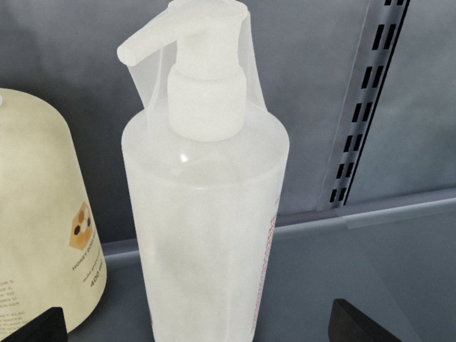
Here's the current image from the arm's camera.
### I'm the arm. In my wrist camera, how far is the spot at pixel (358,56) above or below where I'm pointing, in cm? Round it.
Should be 6 cm up.

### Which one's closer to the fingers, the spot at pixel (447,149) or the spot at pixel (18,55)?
Pretty sure it's the spot at pixel (18,55).

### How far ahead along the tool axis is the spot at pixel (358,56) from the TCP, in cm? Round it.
Roughly 13 cm ahead of the tips.

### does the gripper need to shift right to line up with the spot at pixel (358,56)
Yes

